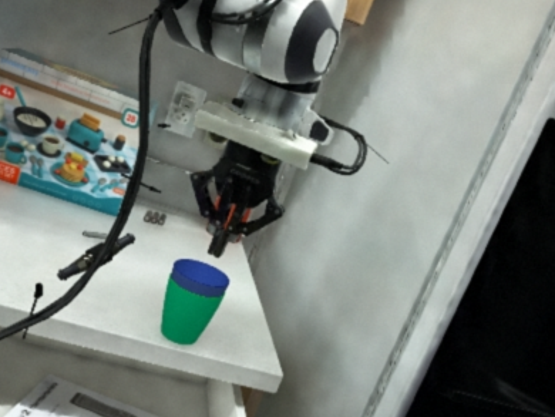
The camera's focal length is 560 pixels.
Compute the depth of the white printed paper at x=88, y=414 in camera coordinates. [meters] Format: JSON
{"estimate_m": 0.774}
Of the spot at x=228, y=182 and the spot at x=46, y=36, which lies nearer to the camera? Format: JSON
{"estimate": "spot at x=228, y=182"}
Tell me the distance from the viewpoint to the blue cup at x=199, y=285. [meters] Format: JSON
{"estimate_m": 0.698}
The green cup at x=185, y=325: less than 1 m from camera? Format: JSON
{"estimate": true}
